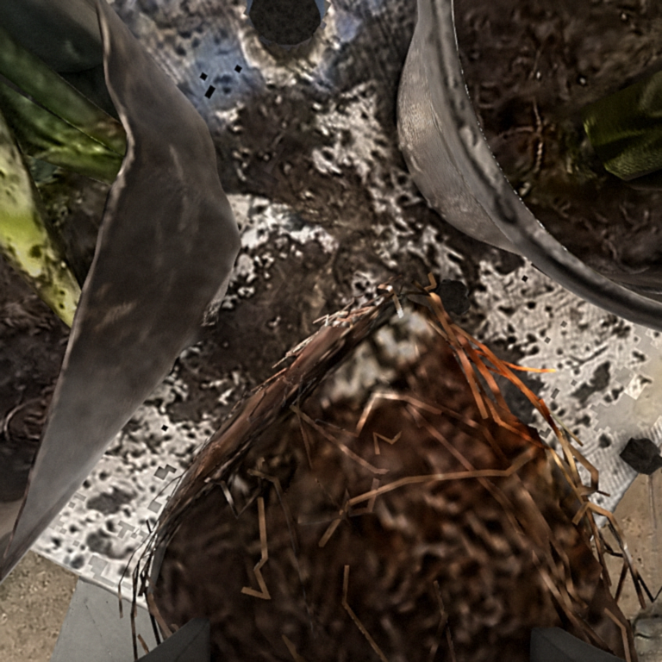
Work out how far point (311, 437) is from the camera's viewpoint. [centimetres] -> 13.0 centimetres
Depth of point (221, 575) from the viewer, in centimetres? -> 13.6 centimetres
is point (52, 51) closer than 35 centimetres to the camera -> Yep
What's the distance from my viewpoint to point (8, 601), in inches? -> 37.2 inches
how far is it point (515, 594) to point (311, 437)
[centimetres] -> 5.4 centimetres
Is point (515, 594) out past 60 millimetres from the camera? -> Yep
